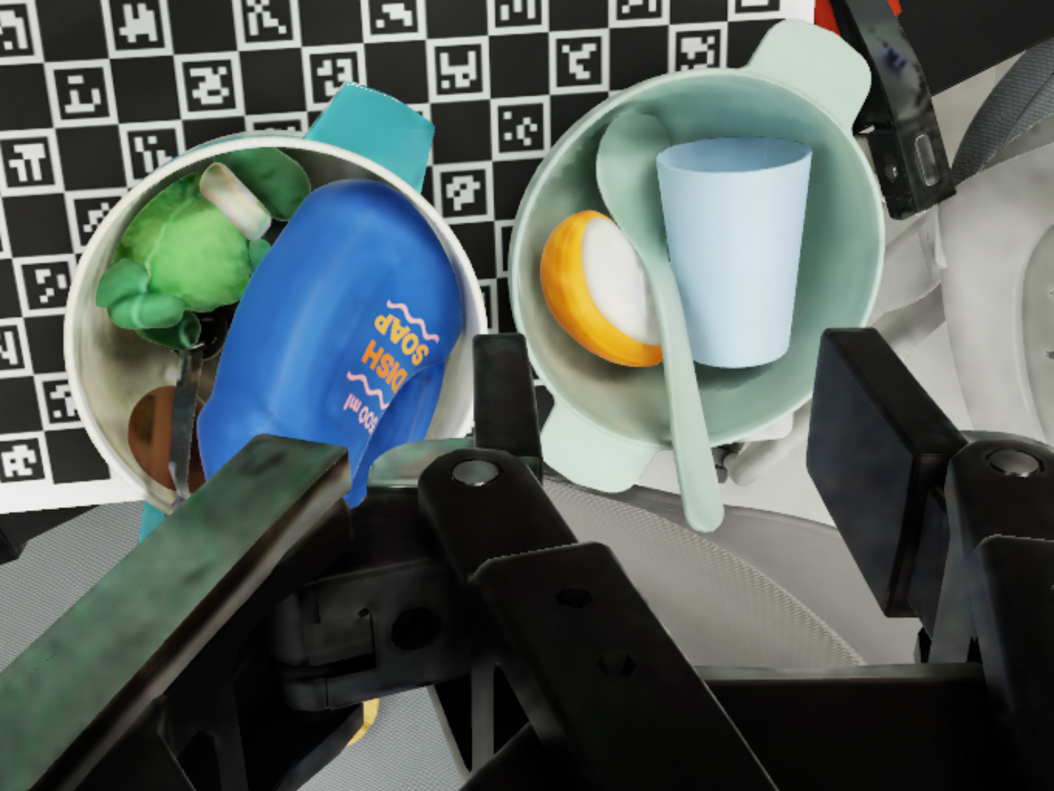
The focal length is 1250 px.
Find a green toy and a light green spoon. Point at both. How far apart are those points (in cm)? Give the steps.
Green toy: at (192, 253), depth ≈ 38.1 cm
Light green spoon: at (633, 191), depth ≈ 41.6 cm
Gap in the image plane ≈ 14.1 cm
Depth gap = 41.6 − 38.1 = 3.5 cm
Straight-line distance = √(gap in the image plane² + depth gap²) = √(14.1² + 3.5²) = 14.5 cm
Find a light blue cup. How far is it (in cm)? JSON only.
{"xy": [731, 203], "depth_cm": 38.3}
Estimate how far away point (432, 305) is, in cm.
39.1
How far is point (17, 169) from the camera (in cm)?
40.1
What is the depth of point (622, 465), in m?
0.408
